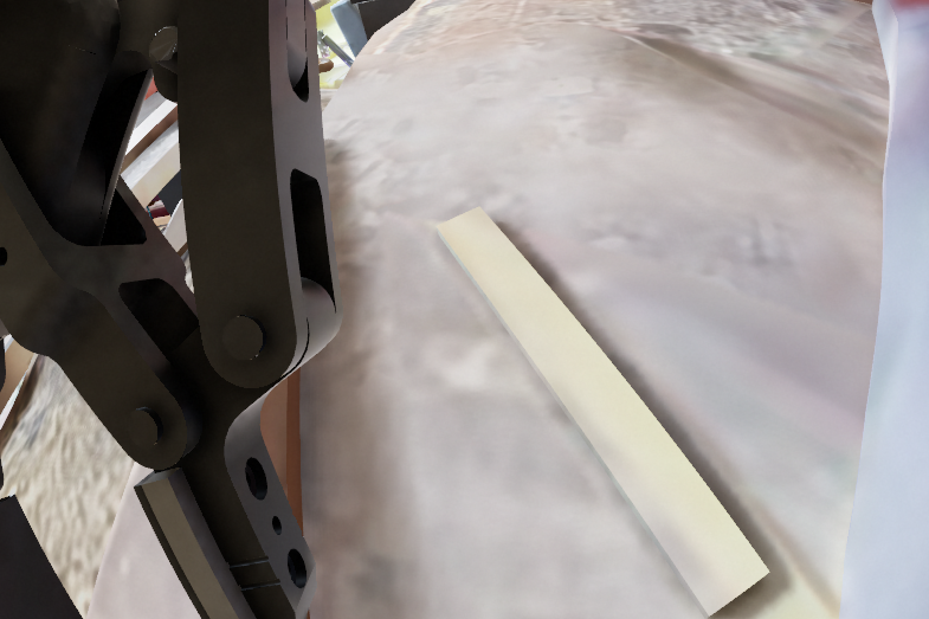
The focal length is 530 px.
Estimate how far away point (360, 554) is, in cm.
15.5
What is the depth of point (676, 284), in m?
0.193
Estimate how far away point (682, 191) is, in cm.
22.2
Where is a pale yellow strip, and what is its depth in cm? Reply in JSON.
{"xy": [703, 540], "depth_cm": 13.5}
